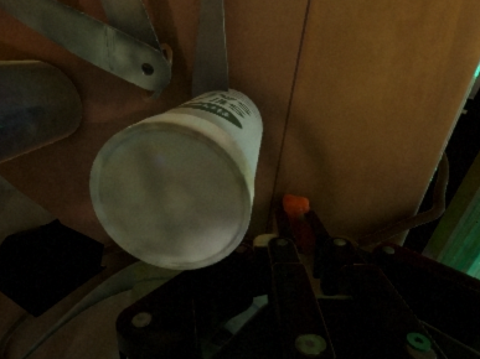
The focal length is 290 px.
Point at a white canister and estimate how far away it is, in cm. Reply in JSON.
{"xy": [206, 190], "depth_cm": 7.1}
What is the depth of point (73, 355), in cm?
13.2
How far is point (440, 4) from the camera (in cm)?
12.5
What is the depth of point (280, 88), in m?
0.145
